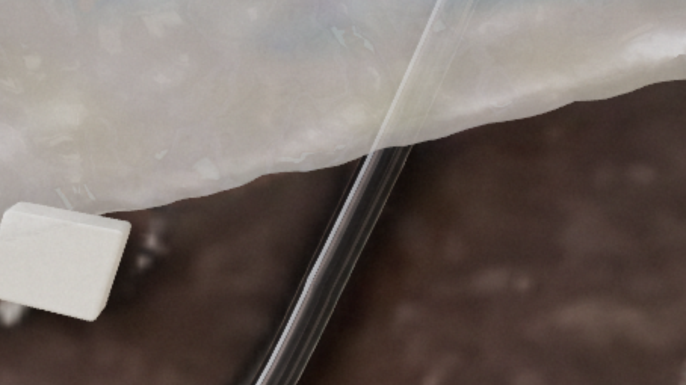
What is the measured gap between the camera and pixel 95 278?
17.8 centimetres

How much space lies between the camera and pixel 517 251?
0.183 metres

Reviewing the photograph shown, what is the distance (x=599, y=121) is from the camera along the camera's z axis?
7.01 inches

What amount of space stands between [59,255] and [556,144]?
0.261 feet

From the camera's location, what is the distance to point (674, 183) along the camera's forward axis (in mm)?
180

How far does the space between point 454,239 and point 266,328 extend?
34mm

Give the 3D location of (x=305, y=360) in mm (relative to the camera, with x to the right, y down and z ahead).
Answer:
(-6, 27, 181)

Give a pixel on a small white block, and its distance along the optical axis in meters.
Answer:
(80, 260), 0.177 meters

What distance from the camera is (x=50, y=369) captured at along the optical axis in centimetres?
18.8

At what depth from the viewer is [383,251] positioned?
0.183 m

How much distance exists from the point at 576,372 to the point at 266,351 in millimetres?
52

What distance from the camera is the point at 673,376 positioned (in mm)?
186

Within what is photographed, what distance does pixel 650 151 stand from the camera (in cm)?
17.9

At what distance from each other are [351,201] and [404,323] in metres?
0.024

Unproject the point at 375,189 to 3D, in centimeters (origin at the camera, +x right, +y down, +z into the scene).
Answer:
(0.5, 0.0, 17.4)
